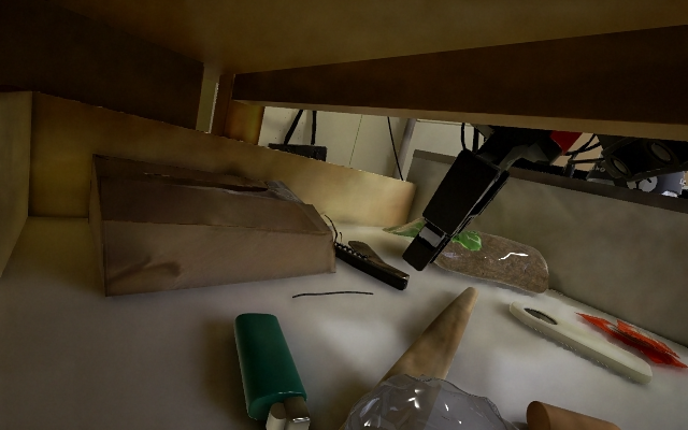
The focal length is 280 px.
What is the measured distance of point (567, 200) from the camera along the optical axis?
0.397m

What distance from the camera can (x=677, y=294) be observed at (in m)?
0.321

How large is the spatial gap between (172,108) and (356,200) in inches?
10.99

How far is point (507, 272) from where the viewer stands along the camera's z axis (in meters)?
0.348

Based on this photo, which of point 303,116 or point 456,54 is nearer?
point 456,54

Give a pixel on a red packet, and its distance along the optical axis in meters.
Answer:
(651,352), 0.262 meters

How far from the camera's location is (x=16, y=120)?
0.165 metres

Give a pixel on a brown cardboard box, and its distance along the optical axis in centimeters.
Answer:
(141,214), 14.8 centimeters

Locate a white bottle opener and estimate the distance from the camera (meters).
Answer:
(630,361), 0.224 meters

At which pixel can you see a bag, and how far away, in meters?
(490, 251), 0.362 meters

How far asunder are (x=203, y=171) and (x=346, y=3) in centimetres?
23.4

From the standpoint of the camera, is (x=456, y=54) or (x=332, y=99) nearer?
(x=456, y=54)

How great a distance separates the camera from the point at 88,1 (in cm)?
19.7

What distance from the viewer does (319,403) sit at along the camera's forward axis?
0.126 metres

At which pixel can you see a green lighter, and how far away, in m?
[268, 371], 0.119 m

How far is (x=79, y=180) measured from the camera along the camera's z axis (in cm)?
24.0

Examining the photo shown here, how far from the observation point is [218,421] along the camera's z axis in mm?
107

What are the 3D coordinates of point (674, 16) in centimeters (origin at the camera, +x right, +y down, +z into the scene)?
(9.3, -5.6, 7.9)

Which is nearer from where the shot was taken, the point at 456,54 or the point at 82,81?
the point at 456,54

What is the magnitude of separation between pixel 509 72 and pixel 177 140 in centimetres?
28.3

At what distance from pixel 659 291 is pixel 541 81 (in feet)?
1.303

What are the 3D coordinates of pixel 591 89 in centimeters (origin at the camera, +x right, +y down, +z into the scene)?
(8.3, -4.2, 9.5)
